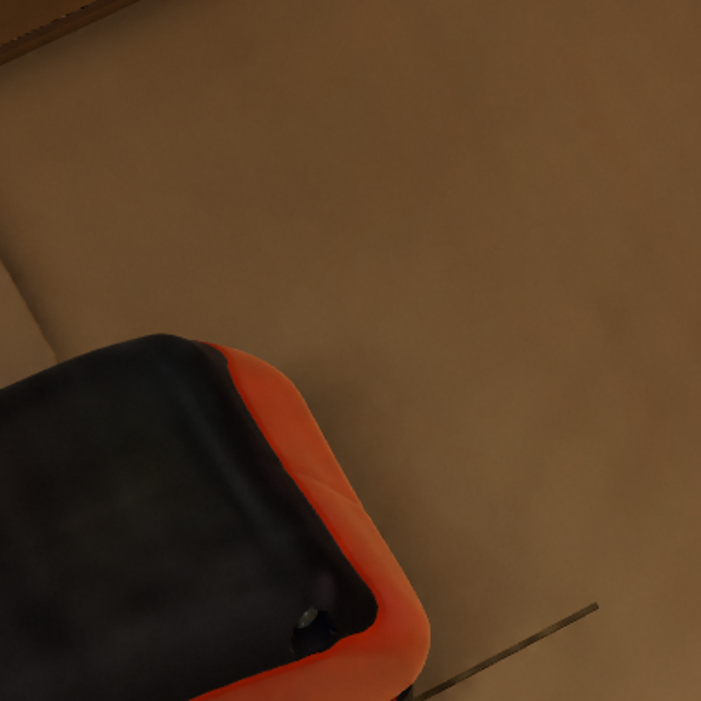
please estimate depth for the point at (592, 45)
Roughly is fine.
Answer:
51 centimetres
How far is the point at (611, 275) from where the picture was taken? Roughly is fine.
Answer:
50 centimetres
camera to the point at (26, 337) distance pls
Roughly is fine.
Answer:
48 centimetres
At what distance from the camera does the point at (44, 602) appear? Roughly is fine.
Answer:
39 centimetres
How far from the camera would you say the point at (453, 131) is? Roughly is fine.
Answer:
50 centimetres
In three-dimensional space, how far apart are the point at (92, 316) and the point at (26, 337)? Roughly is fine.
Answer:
1 centimetre
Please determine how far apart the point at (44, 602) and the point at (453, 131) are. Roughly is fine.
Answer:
13 centimetres
